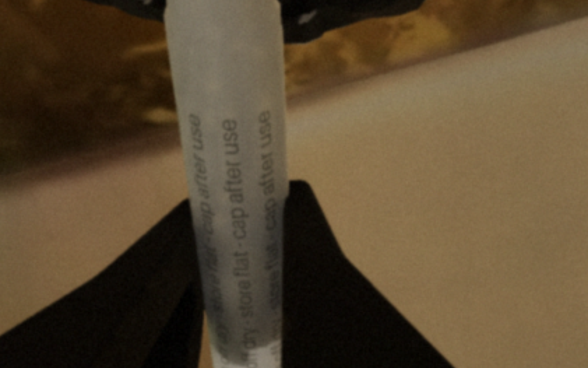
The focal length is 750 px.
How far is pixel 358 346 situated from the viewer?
0.071 m

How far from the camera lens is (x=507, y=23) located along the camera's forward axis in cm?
65.8

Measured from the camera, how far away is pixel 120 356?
85 millimetres

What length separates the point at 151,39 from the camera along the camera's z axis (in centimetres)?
68.4

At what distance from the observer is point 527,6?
2.103ft

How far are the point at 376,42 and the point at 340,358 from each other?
63.3 centimetres

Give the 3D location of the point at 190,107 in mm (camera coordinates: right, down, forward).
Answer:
(-14, -10, 102)

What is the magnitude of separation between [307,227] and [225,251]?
1.9cm

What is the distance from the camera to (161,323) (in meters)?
0.102

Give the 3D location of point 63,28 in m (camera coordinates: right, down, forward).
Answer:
(-0.205, -0.139, 0.675)

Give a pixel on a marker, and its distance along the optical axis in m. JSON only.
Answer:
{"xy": [239, 147], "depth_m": 0.104}

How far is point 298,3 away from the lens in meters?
0.323

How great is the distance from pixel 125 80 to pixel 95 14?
0.280 feet

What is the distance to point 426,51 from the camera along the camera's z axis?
2.260 feet
